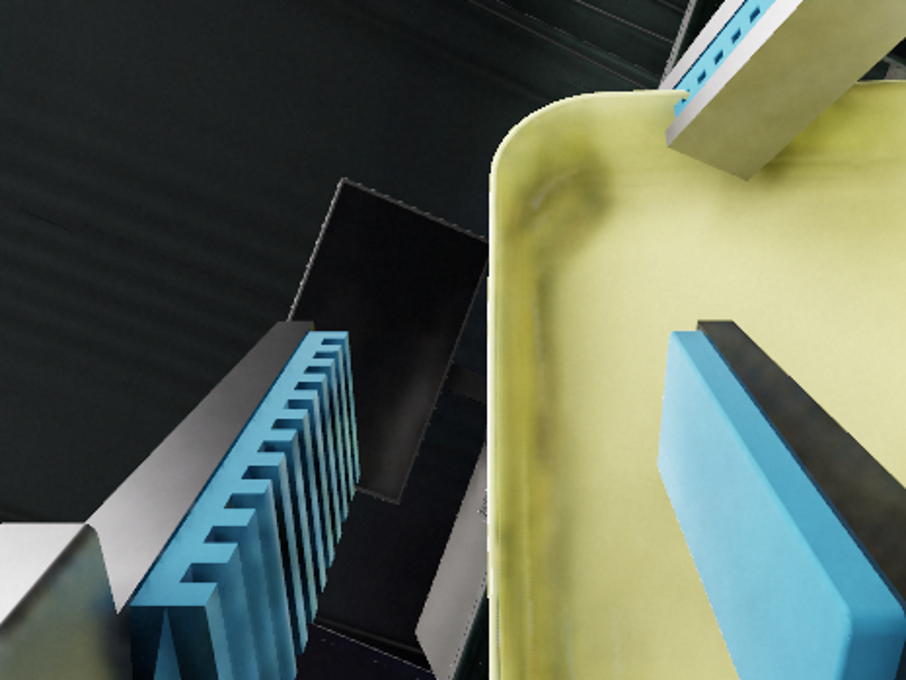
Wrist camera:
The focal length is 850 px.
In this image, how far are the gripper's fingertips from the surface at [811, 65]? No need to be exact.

The surface at [811, 65] lies roughly 3 in from the fingertips.

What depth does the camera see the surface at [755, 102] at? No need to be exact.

The camera is separated from the surface at [755, 102] by 5 in.

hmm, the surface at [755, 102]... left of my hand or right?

Relative to the gripper, the surface at [755, 102] is on the right.

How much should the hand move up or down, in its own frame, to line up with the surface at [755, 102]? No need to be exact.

The gripper's vertical error to the surface at [755, 102], expressed in its own frame, is 1 in up.

